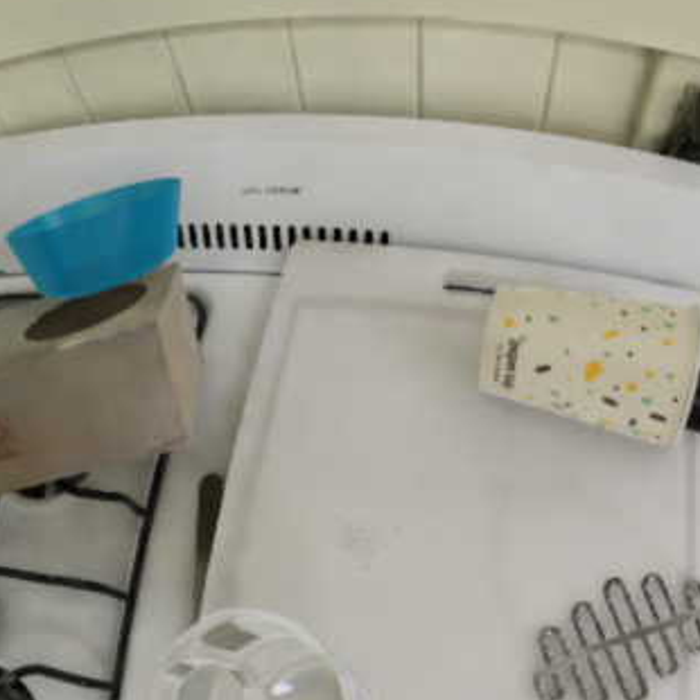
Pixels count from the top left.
Tell me how far it is between the blue plastic container near <62, 235> and pixel <592, 114>. [cm] Reply in plain English. It comes to 34.1cm.
How far away does the patterned white cup near <615, 344> sit from the point where this was shot in cm? Reply in plain English. Maybe 32.0cm.
If I drew a straight line from the patterned white cup near <615, 344> to pixel <37, 364>, how long would it be in cm? Reply in plain English. I get 29.8cm.
From this vantage point, how far off is the blue plastic container near <62, 235> in cm? Reply in plain English. 36.8cm.
Find which of pixel <432, 299> and pixel <326, 622> lies farther from the camera. Reply in plain English. Pixel <432, 299> is further.
What distance is pixel <37, 364> from the camera at in cm? Reply in plain English. It's roughly 33.4cm from the lens.
If you measured straight from pixel <326, 622> to pixel <484, 692> with a ruler, what would you get in cm? Reply in plain English. roughly 9.2cm
farther from camera: pixel <592, 114> than pixel <484, 692>? yes
